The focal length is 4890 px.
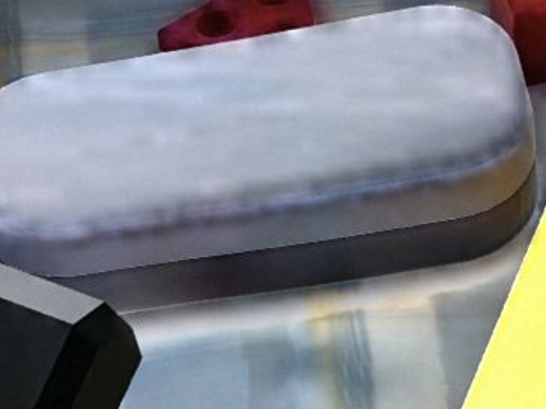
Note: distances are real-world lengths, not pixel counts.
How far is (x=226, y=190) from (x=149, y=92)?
0.159 ft

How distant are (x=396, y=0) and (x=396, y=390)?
16.7 cm

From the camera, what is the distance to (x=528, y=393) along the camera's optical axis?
4.200 feet

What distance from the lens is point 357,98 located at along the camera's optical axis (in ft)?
4.536

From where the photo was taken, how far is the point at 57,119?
4.549ft

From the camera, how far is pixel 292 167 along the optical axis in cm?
136.4

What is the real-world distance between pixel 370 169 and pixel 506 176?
0.127ft

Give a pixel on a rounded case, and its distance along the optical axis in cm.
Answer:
(110, 187), 136.3 cm

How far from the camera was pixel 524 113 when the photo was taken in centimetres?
137.6

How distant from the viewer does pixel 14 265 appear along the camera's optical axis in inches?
53.79

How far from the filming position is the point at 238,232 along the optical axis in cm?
136.0

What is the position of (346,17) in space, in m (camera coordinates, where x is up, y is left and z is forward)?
(0.056, -0.022, 1.468)

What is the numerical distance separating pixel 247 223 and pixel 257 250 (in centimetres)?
1.1

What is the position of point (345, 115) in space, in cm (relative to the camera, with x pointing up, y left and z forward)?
(2.5, -2.0, 137.8)

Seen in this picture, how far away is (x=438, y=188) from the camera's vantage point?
53.62 inches
